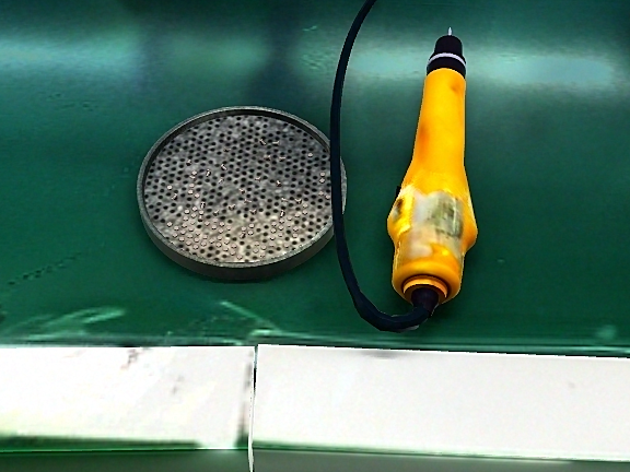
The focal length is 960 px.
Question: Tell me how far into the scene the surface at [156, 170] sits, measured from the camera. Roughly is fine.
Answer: 57 centimetres

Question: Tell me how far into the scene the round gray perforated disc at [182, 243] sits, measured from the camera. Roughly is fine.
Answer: 54 centimetres

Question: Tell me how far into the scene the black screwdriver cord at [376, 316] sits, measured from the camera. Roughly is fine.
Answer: 48 centimetres

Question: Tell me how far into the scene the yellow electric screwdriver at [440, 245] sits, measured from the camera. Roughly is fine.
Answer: 51 centimetres

